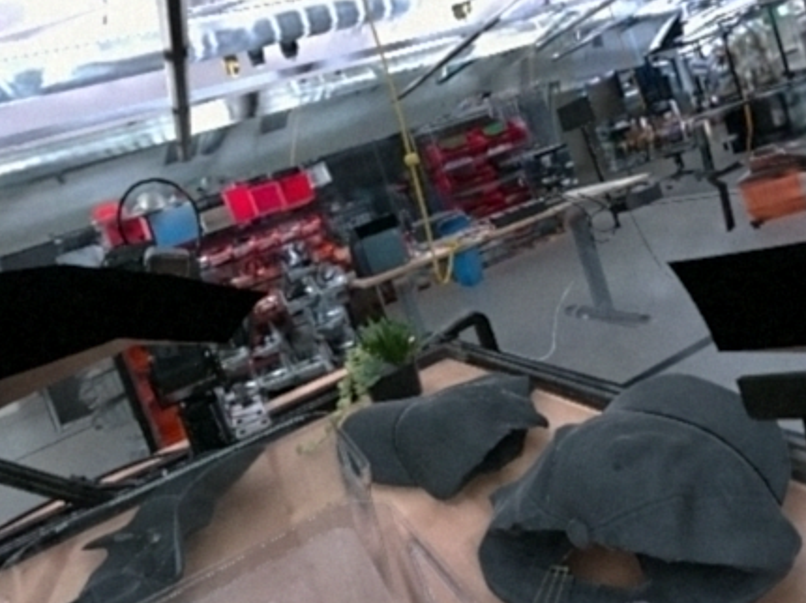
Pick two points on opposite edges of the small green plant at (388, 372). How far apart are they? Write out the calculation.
Real span: about 10.1 cm
Edge pixels: (348, 360), (421, 383)
Span in pixels = sqrt((421 - 348)^2 + (383 - 360)^2) = 77 px
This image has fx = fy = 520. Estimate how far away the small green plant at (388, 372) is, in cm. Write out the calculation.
Distance = focal length * real span / span in pixels = 520 * 10.1 / 77 = 68.2 cm
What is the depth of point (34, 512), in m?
0.752
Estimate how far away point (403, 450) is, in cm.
50.4
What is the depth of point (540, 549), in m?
0.343
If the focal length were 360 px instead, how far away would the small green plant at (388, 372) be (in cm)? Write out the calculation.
Distance = focal length * real span / span in pixels = 360 * 10.1 / 77 = 47.2 cm
